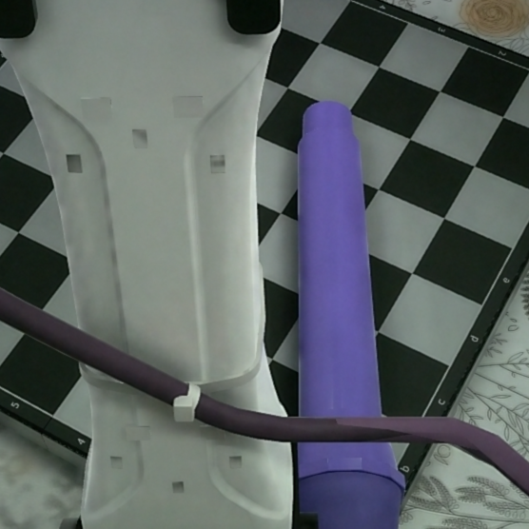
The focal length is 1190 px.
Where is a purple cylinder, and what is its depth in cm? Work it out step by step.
Pixel: (329, 261)
Edge pixels: (298, 259), (369, 258)
Span in pixels = sqrt((369 - 298)**2 + (259 - 258)**2) = 71 px
Physical span ~ 3.2 cm
Distance from the camera = focal length * physical span / span in pixels = 1190 * 3.2 / 71 = 53.6 cm
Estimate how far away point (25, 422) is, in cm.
53.4
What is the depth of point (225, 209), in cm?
28.0
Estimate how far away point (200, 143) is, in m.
0.268
